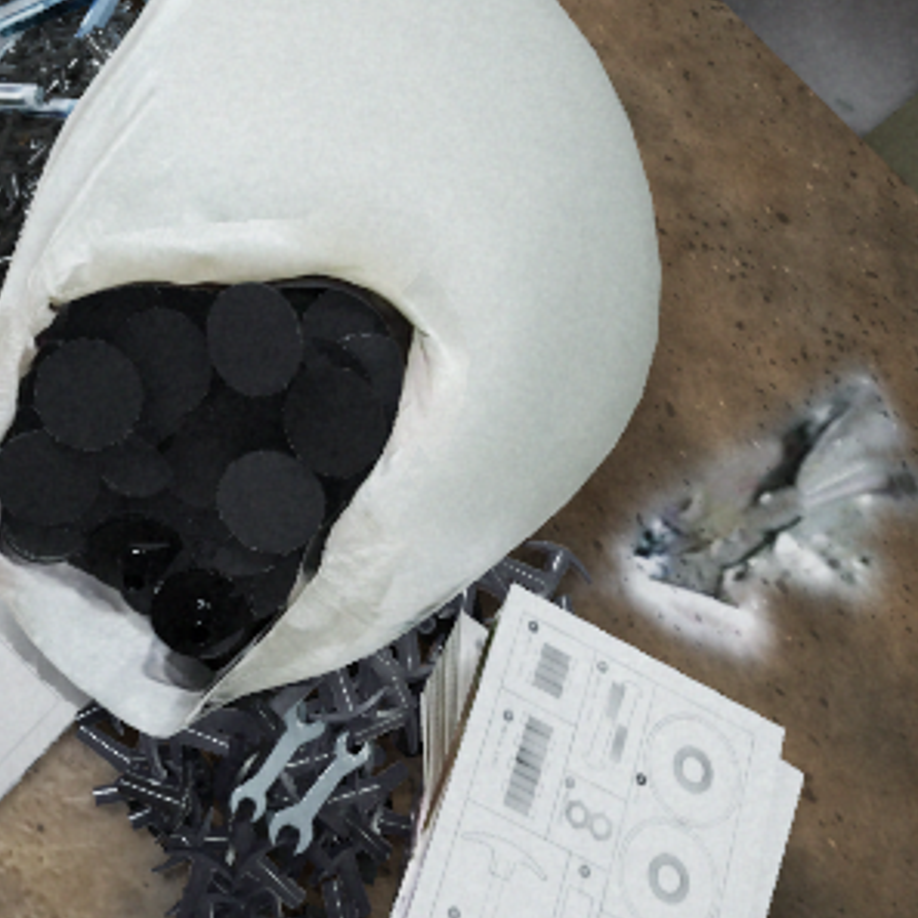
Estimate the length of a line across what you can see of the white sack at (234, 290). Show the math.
Real span ≈ 42.8 cm
Endpoints: (40, 180), (580, 486)
Span in pixels = √((580 − 40)² + (486 − 180)²) = 621 px
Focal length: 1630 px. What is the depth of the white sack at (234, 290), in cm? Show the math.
Distance = focal length × real span / span in pixels = 1630 × 42.8 / 621 = 112.3 cm
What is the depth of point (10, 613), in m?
1.244
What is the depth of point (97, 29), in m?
1.329
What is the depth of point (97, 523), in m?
1.188
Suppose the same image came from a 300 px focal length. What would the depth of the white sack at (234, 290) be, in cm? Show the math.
Distance = focal length × real span / span in pixels = 300 × 42.8 / 621 = 20.7 cm
